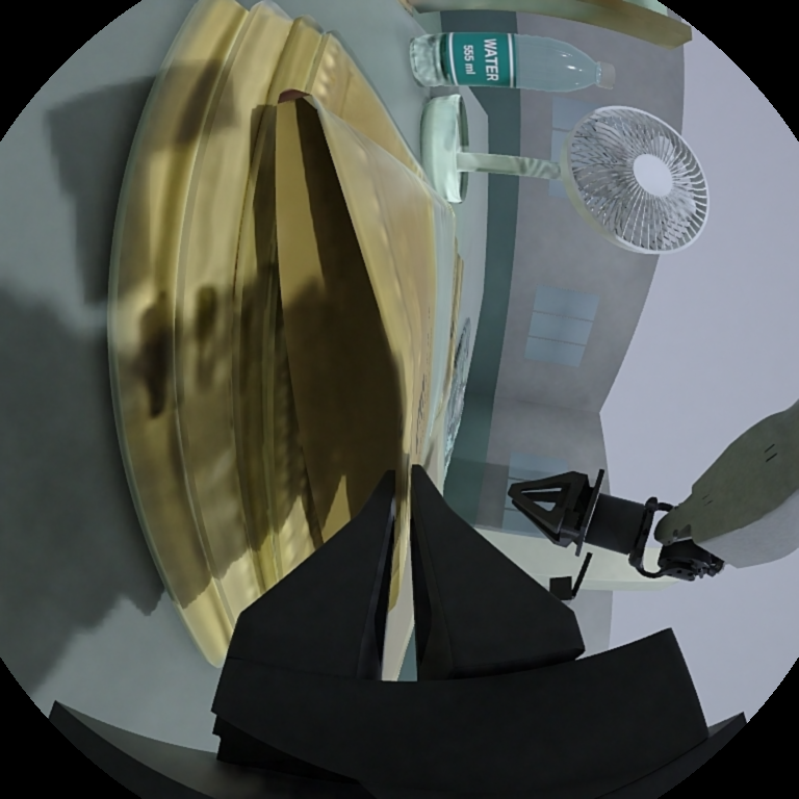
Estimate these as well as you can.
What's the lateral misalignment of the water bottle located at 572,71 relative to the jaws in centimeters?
Probably 15.0 centimetres to the right.
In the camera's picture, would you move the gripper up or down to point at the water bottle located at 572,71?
Up, in the image.
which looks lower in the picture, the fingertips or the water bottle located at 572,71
The fingertips are lower in the picture.
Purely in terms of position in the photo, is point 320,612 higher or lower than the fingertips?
In the photo, point 320,612 appears lower than the fingertips.
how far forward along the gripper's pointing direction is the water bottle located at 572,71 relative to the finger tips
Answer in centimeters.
The water bottle located at 572,71 is 19.4 centimetres ahead.
